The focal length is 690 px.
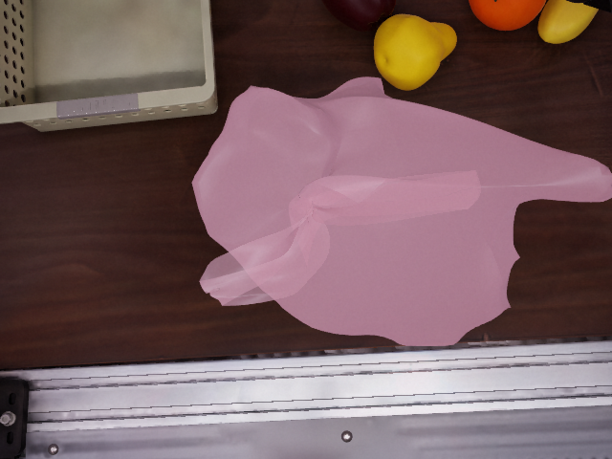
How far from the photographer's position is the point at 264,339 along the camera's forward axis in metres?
0.65

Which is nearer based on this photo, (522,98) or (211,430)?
(211,430)

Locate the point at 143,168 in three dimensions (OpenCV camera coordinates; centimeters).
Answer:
(-16.1, -6.0, 68.8)

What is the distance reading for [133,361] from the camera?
0.67m

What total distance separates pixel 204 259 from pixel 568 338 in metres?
0.35

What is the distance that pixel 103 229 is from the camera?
68.0cm

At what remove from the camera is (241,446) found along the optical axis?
0.63 metres

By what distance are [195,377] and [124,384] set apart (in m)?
0.07

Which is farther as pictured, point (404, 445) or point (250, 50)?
point (250, 50)

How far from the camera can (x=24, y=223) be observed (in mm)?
686

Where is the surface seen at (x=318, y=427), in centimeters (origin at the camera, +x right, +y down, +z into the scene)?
(1.2, 18.1, 63.2)

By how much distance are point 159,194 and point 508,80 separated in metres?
0.36

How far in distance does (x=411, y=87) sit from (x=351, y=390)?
0.29 meters

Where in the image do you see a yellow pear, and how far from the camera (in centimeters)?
(403, 51), 62.8 centimeters

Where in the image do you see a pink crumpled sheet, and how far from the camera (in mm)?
(402,250), 541 mm

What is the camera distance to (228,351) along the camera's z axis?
65.3cm

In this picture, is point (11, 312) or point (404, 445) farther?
point (11, 312)

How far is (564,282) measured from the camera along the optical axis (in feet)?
2.12

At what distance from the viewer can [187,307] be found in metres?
0.66
